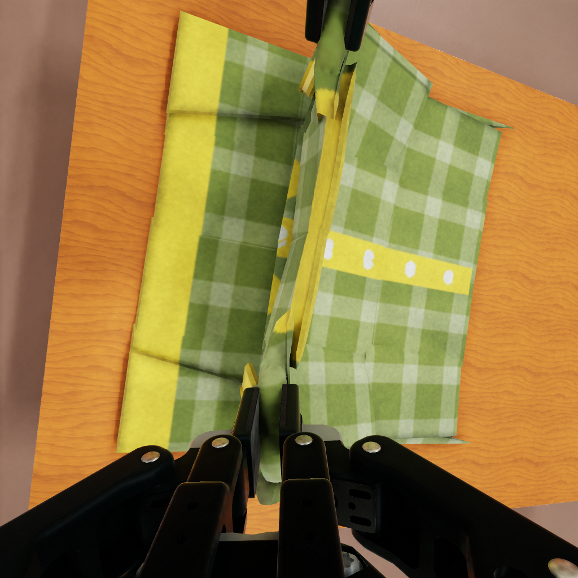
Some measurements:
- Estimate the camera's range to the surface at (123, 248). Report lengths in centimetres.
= 24.2
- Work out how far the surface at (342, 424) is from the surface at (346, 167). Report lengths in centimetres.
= 16.4
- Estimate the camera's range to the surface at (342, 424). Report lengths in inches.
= 10.5
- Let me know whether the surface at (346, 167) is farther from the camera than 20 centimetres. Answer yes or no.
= Yes.
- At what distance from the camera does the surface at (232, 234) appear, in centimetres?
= 26.0
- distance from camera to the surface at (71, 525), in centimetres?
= 9.4
